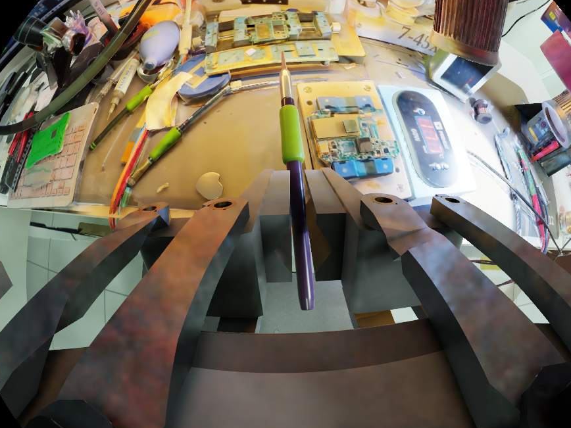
how far away is the hose at pixel <121, 37> from the camera in this shot
(Unit: centimeters) Leave out the unit.
=> 19.0
please estimate depth for the surface at <351, 59>
(Unit: centimeters) Leave out the unit.
=> 23.8
dist the surface at <351, 59> to the hose at pixel <121, 37>? (Unit: centimeters) Leave out the unit.
=> 29.6
